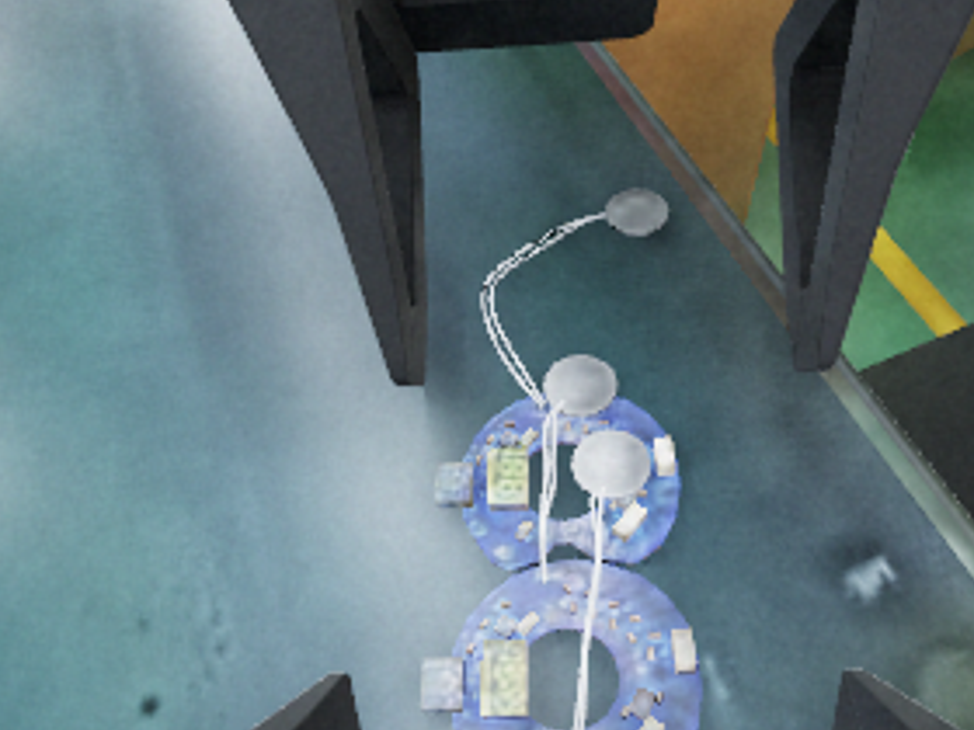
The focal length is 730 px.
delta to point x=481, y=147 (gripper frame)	3.1 cm to the left, then 6.9 cm up, then 15.7 cm forward
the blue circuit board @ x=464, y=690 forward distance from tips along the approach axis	2.6 cm
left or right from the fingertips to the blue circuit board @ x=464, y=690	left
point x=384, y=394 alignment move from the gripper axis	4.9 cm to the left, then 1.7 cm up
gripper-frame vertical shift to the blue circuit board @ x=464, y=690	2.2 cm down
